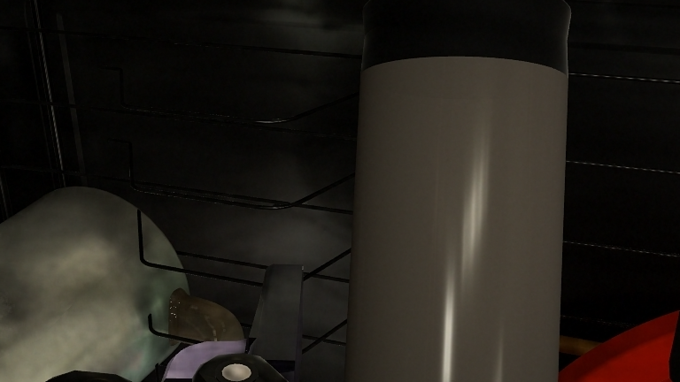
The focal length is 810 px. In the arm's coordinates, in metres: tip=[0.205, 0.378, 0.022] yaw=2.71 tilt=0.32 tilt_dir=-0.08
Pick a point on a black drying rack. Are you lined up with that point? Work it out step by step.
Black drying rack: pixel (56, 128)
Going straight down, the gripper lands at: (492, 260)
Gap right in the image: about -0.168 m
Gap up in the image: about -0.022 m (as if seen from straight overhead; perspective puts the point's pixel above the landing spot)
Image right, in the arm's axes = (cos(yaw), sin(yaw)) = (cos(2.71), sin(2.71)) = (-0.908, 0.418)
Image up, in the arm's axes = (-sin(yaw), cos(yaw)) = (-0.418, -0.908)
Move = gap right * image right + gap up * image up = -0.168 * (-0.908, 0.418) + (-0.022) * (-0.418, -0.908) = (0.162, -0.050) m
Goal = tip + move = (0.205, 0.378) + (0.162, -0.050) = (0.367, 0.328) m
Length of the move = sqrt(0.162^2 + (-0.050)^2) = 0.170 m
Lined up (within 0.02 m)? 0.170 >= 0.02, so no
